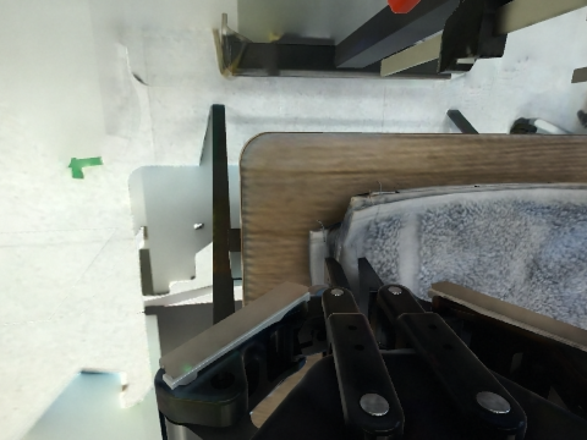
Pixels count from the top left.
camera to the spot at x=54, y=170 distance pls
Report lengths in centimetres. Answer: About 76.4 centimetres
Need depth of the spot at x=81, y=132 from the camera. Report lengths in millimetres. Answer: About 756 millimetres
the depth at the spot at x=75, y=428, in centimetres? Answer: About 94.7 centimetres
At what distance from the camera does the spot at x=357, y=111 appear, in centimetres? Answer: About 89.1 centimetres
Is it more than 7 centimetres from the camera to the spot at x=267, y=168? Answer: Yes
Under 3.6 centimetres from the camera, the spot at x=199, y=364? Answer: No
